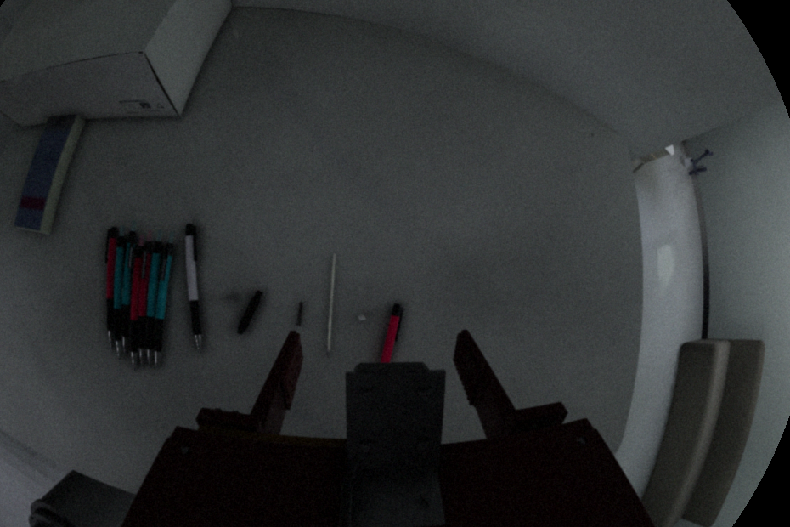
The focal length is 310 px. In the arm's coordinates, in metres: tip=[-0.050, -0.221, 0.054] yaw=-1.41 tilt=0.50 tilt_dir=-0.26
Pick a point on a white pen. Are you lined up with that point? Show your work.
White pen: pixel (191, 279)
Where the gripper would land: (344, 325)
Gap right in the picture ≈ -0.159 m
Gap up in the picture ≈ 0.046 m
Picture right, in the arm's axes = (cos(yaw), sin(yaw)) = (cos(-1.41), sin(-1.41)) = (0.160, -0.987)
Picture up, in the arm's axes = (-sin(yaw), cos(yaw)) = (0.987, 0.160)
Move = gap right · picture right + gap up · picture up = -0.159 · (0.160, -0.987) + 0.046 · (0.987, 0.160) = (0.020, 0.164) m
Goal = tip + move = (-0.050, -0.221) + (0.020, 0.164) = (-0.030, -0.057) m
Distance to move = √(0.020² + 0.164²) = 0.165 m
Lined up (within 0.02 m)? 0.165 ≥ 0.02, so no
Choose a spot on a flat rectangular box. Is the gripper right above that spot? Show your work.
Flat rectangular box: pixel (45, 169)
Where the gripper would land: (344, 325)
Gap right in the picture ≈ -0.397 m
Gap up in the picture ≈ 0.177 m
Picture right, in the arm's axes = (cos(yaw), sin(yaw)) = (cos(-1.41), sin(-1.41)) = (0.160, -0.987)
Picture up, in the arm's axes = (-sin(yaw), cos(yaw)) = (0.987, 0.160)
Move = gap right · picture right + gap up · picture up = -0.397 · (0.160, -0.987) + 0.177 · (0.987, 0.160) = (0.111, 0.420) m
Goal = tip + move = (-0.050, -0.221) + (0.111, 0.420) = (0.061, 0.199) m
Distance to move = √(0.111² + 0.420²) = 0.434 m
Lined up (within 0.02 m)? 0.434 ≥ 0.02, so no
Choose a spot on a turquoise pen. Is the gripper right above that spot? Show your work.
Turquoise pen: pixel (151, 286)
Where the gripper would land: (344, 325)
Gap right in the picture ≈ -0.206 m
Gap up in the picture ≈ 0.036 m
Picture right, in the arm's axes = (cos(yaw), sin(yaw)) = (cos(-1.41), sin(-1.41)) = (0.160, -0.987)
Picture up, in the arm's axes = (-sin(yaw), cos(yaw)) = (0.987, 0.160)
Move = gap right · picture right + gap up · picture up = -0.206 · (0.160, -0.987) + 0.036 · (0.987, 0.160) = (0.003, 0.209) m
Goal = tip + move = (-0.050, -0.221) + (0.003, 0.209) = (-0.047, -0.012) m
Distance to move = √(0.003² + 0.209²) = 0.209 m
Lined up (within 0.02 m)? 0.209 ≥ 0.02, so no
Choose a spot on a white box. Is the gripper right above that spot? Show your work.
White box: pixel (112, 52)
Where the gripper would land: (344, 325)
Gap right in the picture ≈ -0.242 m
Gap up in the picture ≈ 0.244 m
Picture right, in the arm's axes = (cos(yaw), sin(yaw)) = (cos(-1.41), sin(-1.41)) = (0.160, -0.987)
Picture up, in the arm's axes = (-sin(yaw), cos(yaw)) = (0.987, 0.160)
Move = gap right · picture right + gap up · picture up = -0.242 · (0.160, -0.987) + 0.244 · (0.987, 0.160) = (0.202, 0.278) m
Goal = tip + move = (-0.050, -0.221) + (0.202, 0.278) = (0.152, 0.057) m
Distance to move = √(0.202² + 0.278²) = 0.344 m
Lined up (within 0.02 m)? 0.344 ≥ 0.02, so no
